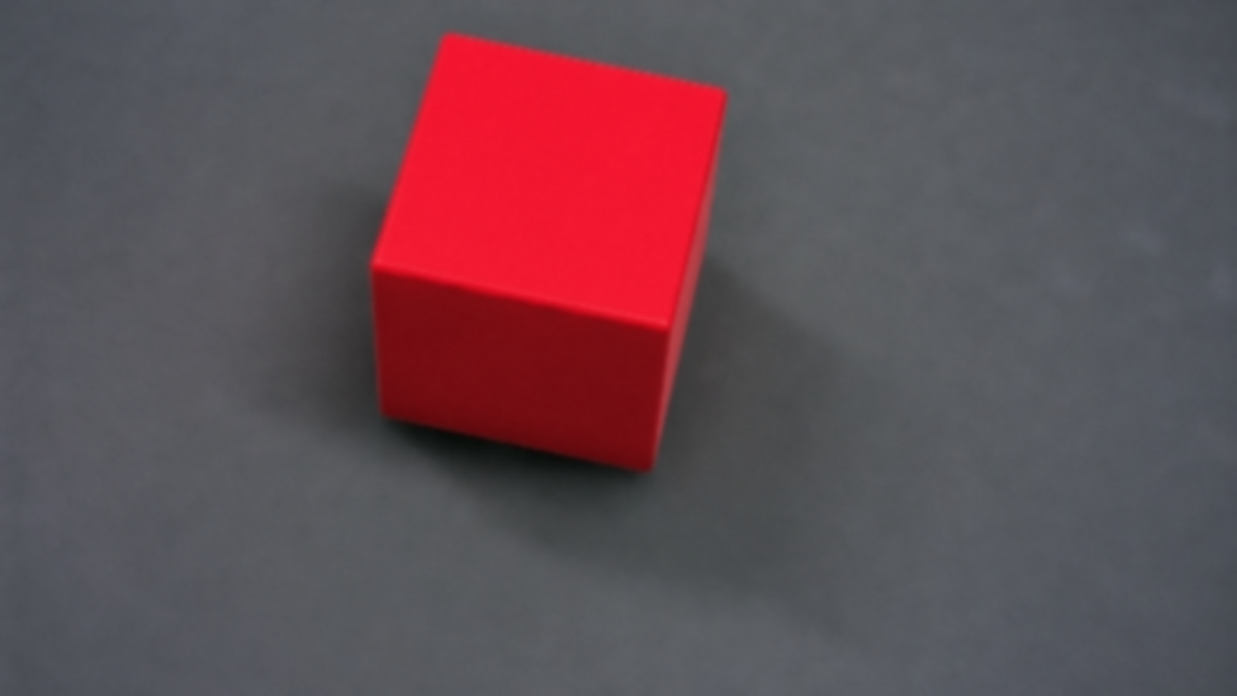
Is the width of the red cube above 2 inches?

no

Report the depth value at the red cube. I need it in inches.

11.3 inches

